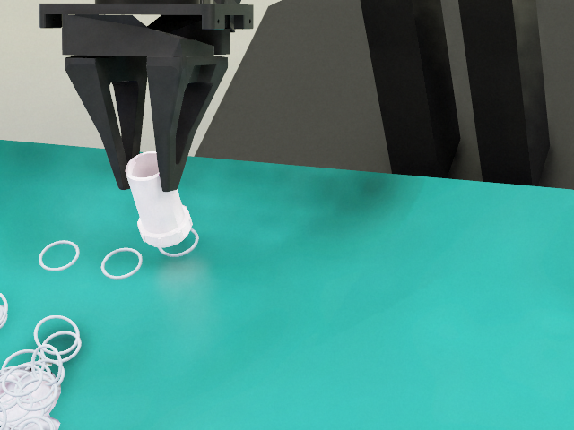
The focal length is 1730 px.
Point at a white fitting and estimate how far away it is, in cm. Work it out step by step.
Position in the image: (171, 222)
Edges: (141, 153), (172, 245)
Size in pixels = √((172 - 141)² + (245 - 153)²) = 97 px
Physical size ≈ 5.5 cm
Distance = focal length × physical size / size in pixels = 1730 × 5.5 / 97 = 98.1 cm
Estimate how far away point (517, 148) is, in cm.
167.3
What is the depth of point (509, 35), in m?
1.576
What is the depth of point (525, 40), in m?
1.612
